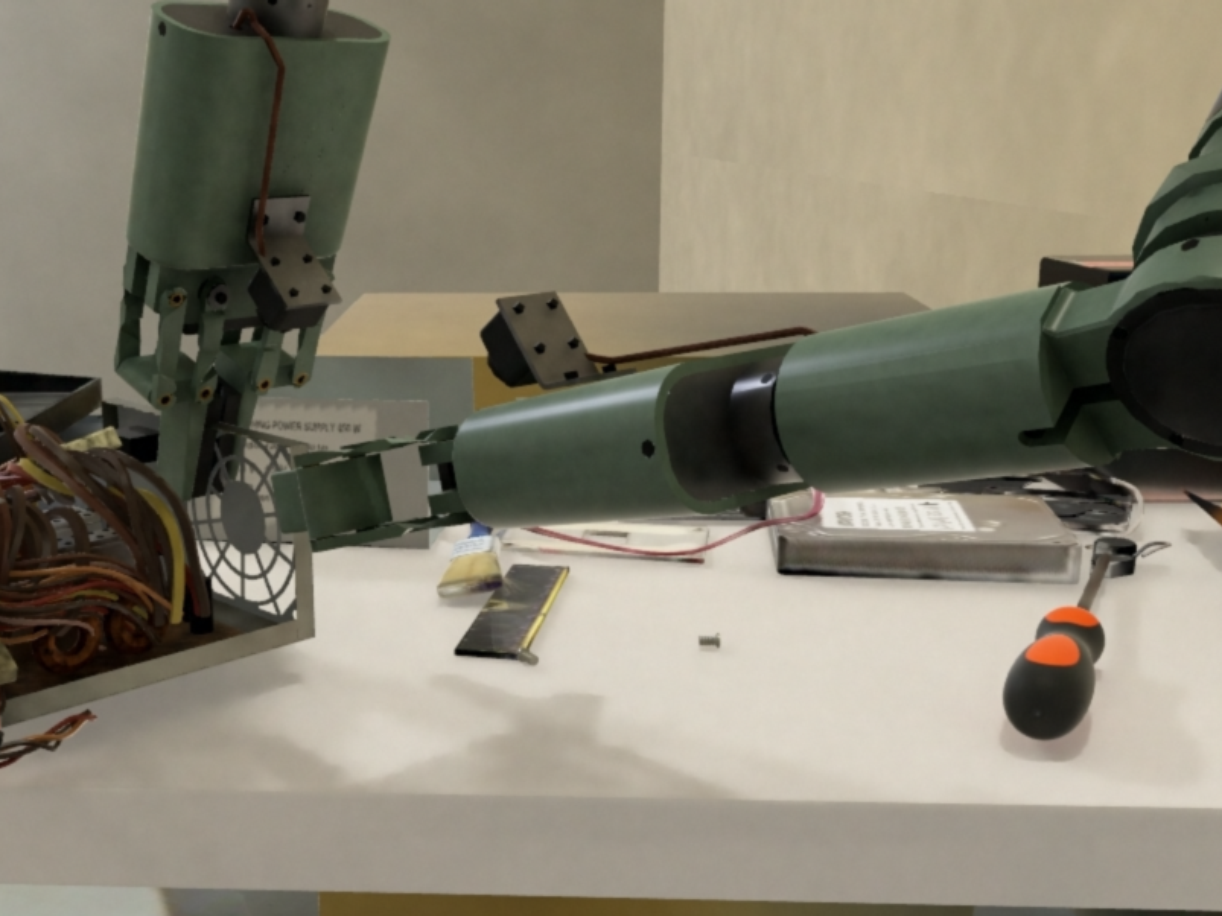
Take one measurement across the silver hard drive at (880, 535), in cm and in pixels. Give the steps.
Physical size ≈ 15.1 cm
Endpoints: (768, 533), (1078, 540)
Apparent size = √((1078 − 768)² + (540 − 533)²) = 310 px
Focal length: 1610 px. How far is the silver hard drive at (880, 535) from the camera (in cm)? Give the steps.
Depth = focal length × physical size ÷ apparent size = 1610 × 15.1 ÷ 310 = 78.4 cm
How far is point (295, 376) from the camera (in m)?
0.701
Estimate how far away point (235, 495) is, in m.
0.695
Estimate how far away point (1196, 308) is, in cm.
36.2
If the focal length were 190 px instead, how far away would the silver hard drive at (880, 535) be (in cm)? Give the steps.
Depth = focal length × physical size ÷ apparent size = 190 × 15.1 ÷ 310 = 9.3 cm
